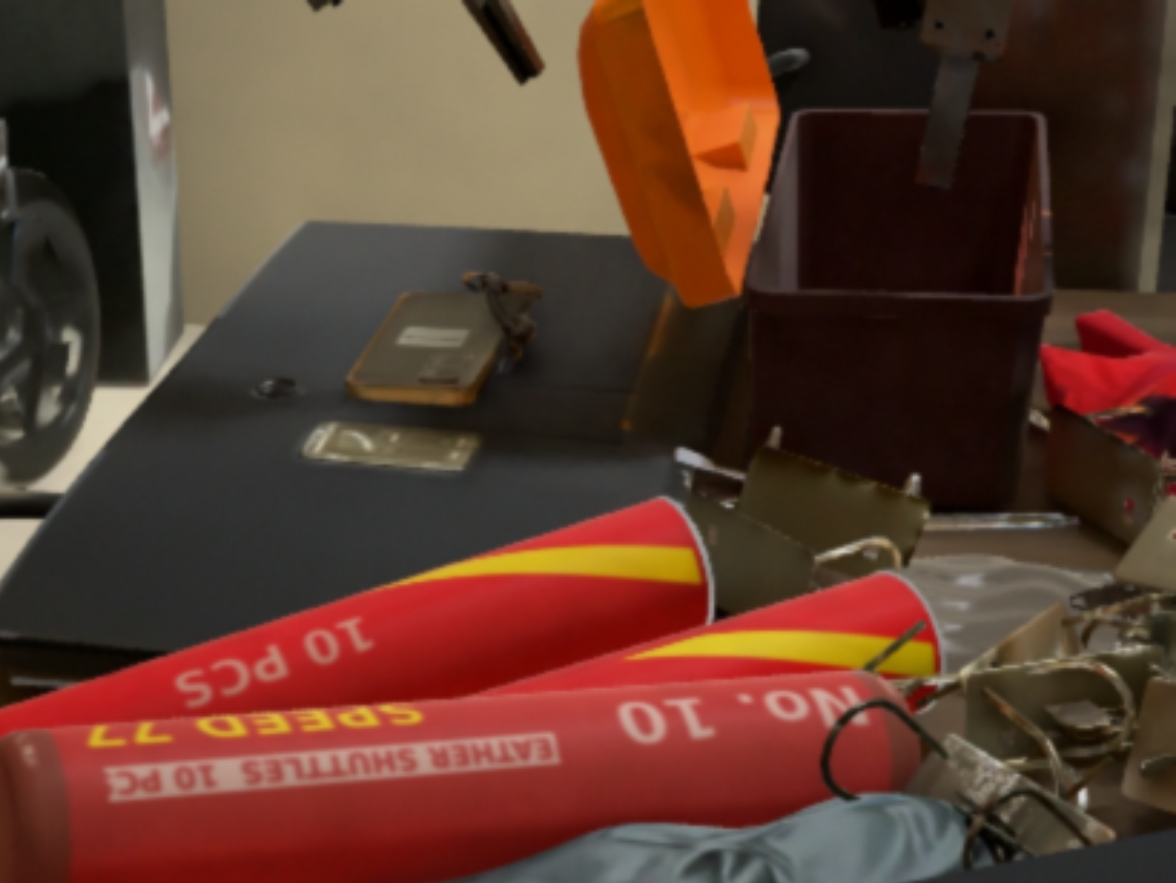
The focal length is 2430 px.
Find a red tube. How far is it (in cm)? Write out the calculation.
Location: (291, 838)
Opposite edges: (436, 699), (455, 879)
Size in the image = √((455 − 436)² + (879 − 699)²) = 181 px
Physical size ≈ 7.2 cm
Depth = focal length × physical size ÷ size in the image = 2430 × 7.2 ÷ 181 = 96.7 cm
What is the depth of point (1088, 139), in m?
1.71
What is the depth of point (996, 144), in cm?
163.3
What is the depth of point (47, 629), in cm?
120.4
